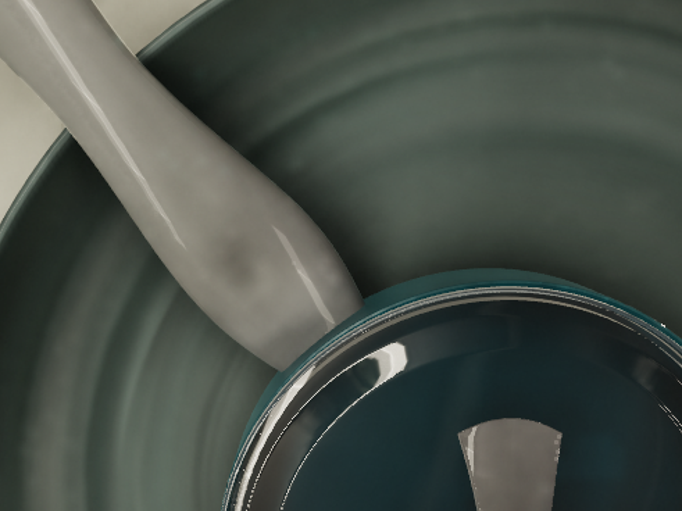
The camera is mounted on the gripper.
Is the camera more than 20 inches away from point x=92, y=313? Yes or no?
No.
Work out how far point x=657, y=202 is from point x=72, y=207. Reply in plain English.
roughly 5.0 inches
How far is point x=592, y=81 from me, looking through this camera? Reply in plain English.
7.4 inches from the camera.
How far apart, point to point, are point x=414, y=215 and point x=592, y=81? Reply in plain English.
About 1.9 inches.
Pick the nearer of point x=657, y=202 and point x=235, y=179. Reply in plain English.
Pretty sure it's point x=235, y=179.
